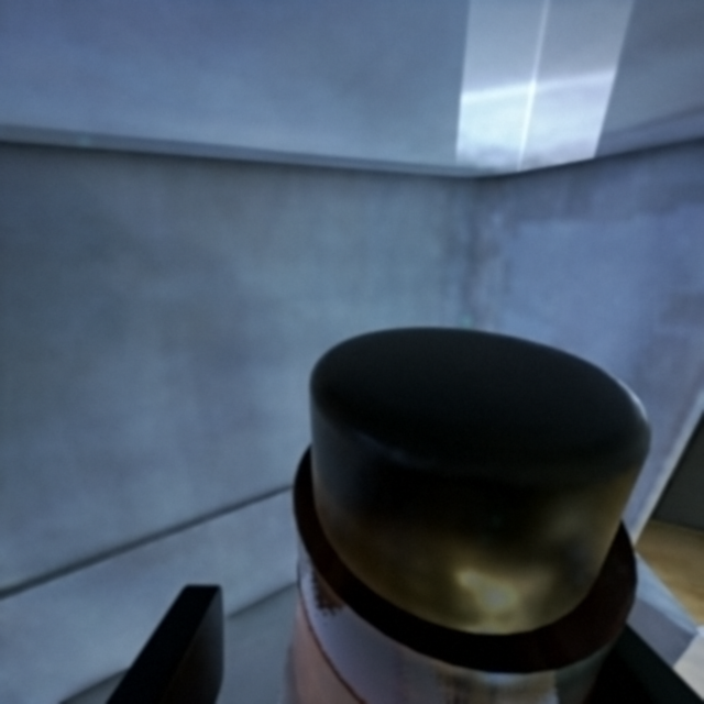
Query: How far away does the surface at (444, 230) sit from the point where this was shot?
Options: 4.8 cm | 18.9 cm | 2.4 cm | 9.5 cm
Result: 18.9 cm
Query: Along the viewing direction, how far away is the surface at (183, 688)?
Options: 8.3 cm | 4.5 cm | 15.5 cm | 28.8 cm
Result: 4.5 cm
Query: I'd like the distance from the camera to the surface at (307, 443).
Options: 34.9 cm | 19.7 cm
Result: 19.7 cm
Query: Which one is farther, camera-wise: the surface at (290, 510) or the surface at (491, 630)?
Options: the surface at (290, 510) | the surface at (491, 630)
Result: the surface at (290, 510)
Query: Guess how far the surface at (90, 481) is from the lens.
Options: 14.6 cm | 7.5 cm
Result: 14.6 cm
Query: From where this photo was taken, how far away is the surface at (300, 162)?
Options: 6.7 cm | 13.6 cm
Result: 13.6 cm
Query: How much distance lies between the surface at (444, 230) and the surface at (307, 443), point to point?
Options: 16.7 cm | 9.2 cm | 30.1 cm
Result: 16.7 cm
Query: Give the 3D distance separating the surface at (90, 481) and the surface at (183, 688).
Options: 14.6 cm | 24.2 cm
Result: 14.6 cm
